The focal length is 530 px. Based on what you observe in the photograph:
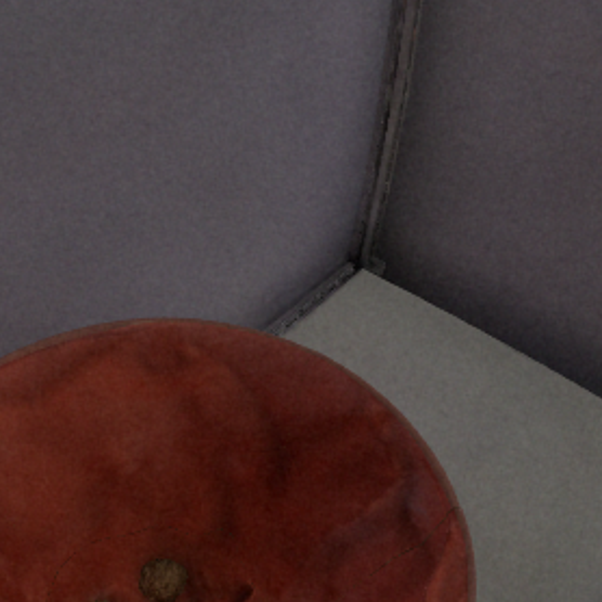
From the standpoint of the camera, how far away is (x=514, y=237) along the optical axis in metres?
0.66

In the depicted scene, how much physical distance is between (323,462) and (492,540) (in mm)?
285

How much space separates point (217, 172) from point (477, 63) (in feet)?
1.19

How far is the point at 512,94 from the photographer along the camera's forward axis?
576mm

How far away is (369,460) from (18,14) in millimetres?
297

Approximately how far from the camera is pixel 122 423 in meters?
0.27

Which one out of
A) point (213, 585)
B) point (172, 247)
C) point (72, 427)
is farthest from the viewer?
point (172, 247)

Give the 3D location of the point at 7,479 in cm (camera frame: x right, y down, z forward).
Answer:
(-13.8, 8.9, 22.0)

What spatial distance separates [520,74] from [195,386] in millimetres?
522

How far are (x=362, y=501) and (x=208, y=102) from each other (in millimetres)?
312

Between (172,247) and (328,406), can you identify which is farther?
(172,247)

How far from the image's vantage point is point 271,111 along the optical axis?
0.47 metres

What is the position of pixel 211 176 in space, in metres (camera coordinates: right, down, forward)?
(-0.075, -0.107, 0.445)

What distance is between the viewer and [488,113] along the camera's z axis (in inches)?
23.84

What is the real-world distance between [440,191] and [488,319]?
194 mm

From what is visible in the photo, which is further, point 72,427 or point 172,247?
point 172,247

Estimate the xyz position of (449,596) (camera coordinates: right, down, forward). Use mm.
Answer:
(59, 107, 172)

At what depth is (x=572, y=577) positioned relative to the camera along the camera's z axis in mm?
424

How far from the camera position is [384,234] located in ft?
2.58

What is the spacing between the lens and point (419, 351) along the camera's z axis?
2.094 feet

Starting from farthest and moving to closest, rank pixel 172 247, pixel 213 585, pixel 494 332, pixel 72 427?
pixel 494 332 > pixel 172 247 > pixel 213 585 > pixel 72 427

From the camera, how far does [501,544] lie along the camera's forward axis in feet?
1.47
